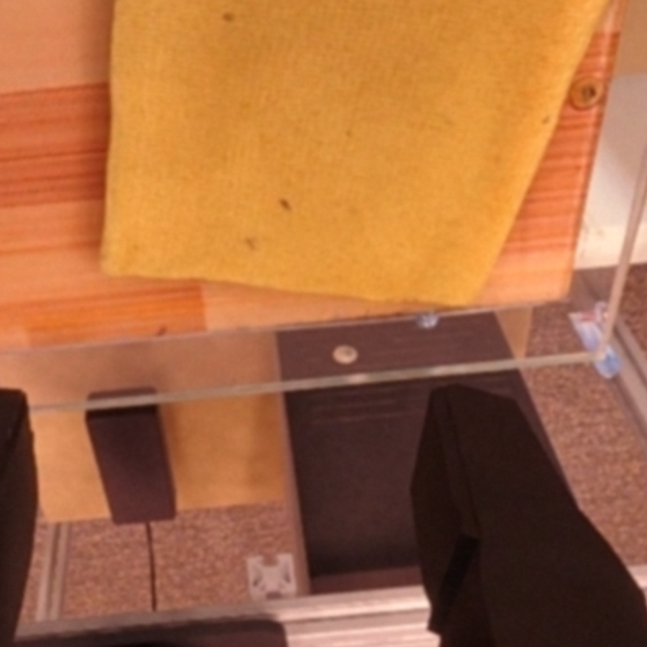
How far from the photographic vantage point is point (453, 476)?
11.3cm

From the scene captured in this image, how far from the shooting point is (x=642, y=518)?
1212mm

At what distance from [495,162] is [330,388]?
1.257 feet

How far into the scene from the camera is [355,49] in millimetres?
200

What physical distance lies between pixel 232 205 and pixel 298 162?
19 mm

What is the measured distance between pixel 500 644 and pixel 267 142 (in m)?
0.143

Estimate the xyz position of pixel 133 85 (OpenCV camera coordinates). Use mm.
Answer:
(-42, -52, 198)

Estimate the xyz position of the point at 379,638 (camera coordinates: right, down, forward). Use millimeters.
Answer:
(23, 128, 364)

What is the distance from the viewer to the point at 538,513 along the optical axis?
0.355 feet

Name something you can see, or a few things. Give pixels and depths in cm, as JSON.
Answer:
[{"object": "yellow cloth", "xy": [321, 111], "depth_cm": 20.7}]

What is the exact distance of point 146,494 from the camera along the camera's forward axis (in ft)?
2.504

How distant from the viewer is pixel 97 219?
0.746ft

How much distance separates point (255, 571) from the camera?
38.7 centimetres

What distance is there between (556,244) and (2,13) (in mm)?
152

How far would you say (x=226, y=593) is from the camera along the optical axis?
121.5cm
